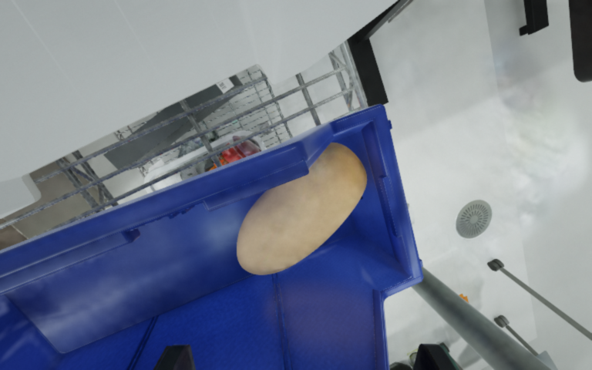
> Distance from the end of the fingers to the surface at 303,327, please. Report lengths in inches.
2.8 inches
> What planar nudge makes the fingers point straight at the surface at 349,151? Report lengths in inches.
right 1.4 inches / up 2.7 inches
> In the camera on the hand, the surface at 589,1 is how much up or down from the gripper center line? Report lengths in inches.
up 7.4 inches
